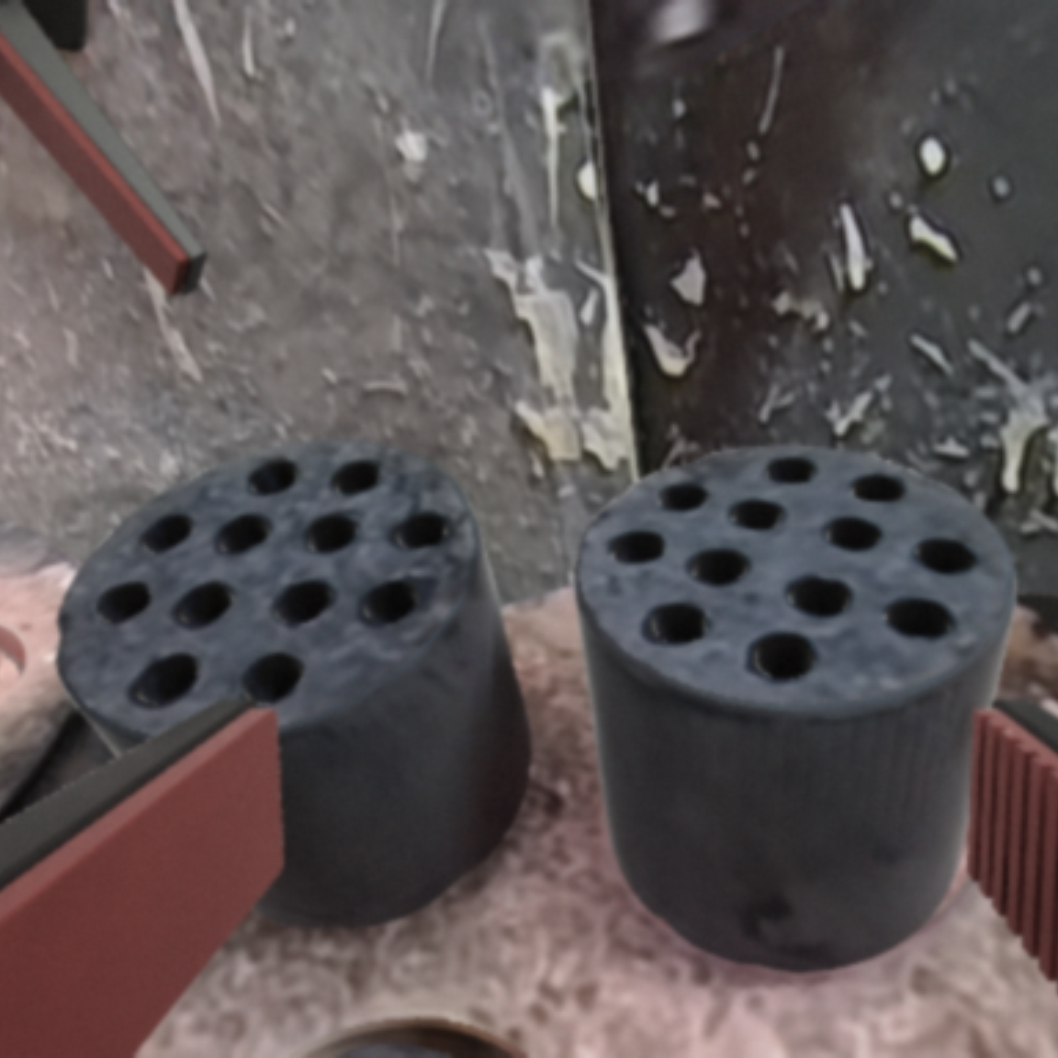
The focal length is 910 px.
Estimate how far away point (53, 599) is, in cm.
40.2
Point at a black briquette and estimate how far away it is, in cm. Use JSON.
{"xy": [825, 761], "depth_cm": 17.8}
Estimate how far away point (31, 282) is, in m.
0.525
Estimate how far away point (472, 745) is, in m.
0.230
